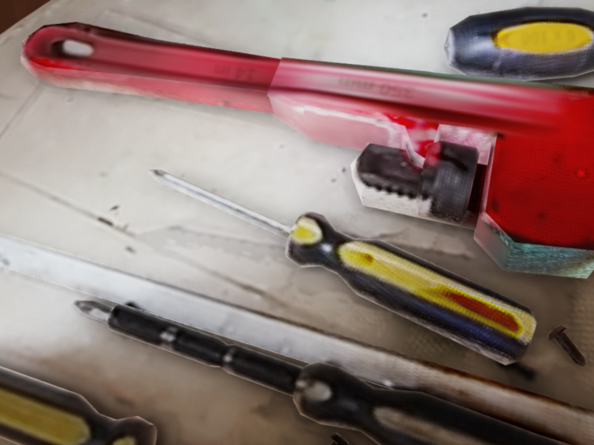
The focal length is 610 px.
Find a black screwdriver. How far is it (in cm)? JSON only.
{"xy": [468, 442], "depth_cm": 17.7}
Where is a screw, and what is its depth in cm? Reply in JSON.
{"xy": [559, 331], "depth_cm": 20.2}
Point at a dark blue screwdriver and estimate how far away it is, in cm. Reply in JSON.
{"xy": [577, 42], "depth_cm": 22.7}
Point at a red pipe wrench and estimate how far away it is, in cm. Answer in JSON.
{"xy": [505, 140], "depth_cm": 21.2}
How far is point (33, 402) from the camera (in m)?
0.196
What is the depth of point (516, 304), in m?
0.197
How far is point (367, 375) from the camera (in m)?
0.207
